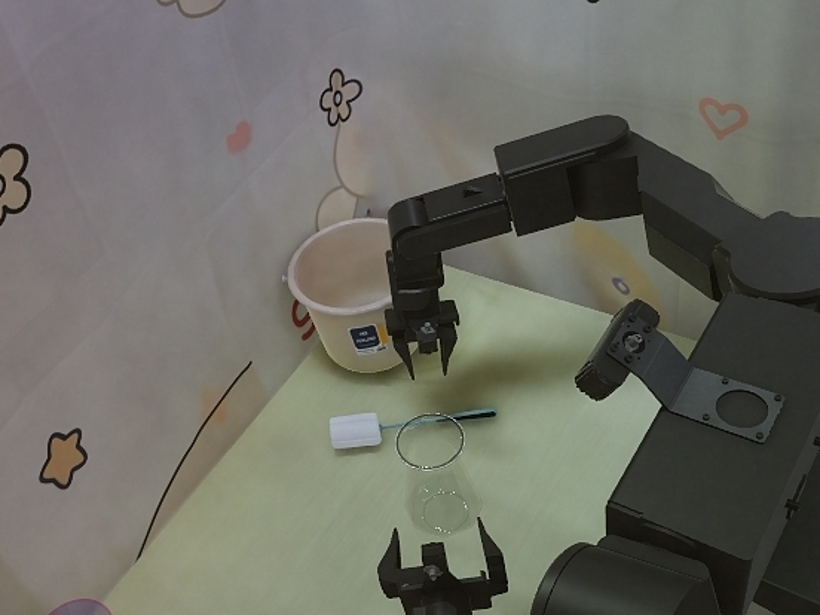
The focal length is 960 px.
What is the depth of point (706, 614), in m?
0.730
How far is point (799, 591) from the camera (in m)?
0.796
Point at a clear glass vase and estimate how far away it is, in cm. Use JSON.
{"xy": [430, 459], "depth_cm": 133.0}
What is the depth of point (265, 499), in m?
1.446
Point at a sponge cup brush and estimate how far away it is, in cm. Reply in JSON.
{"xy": [367, 433], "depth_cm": 144.0}
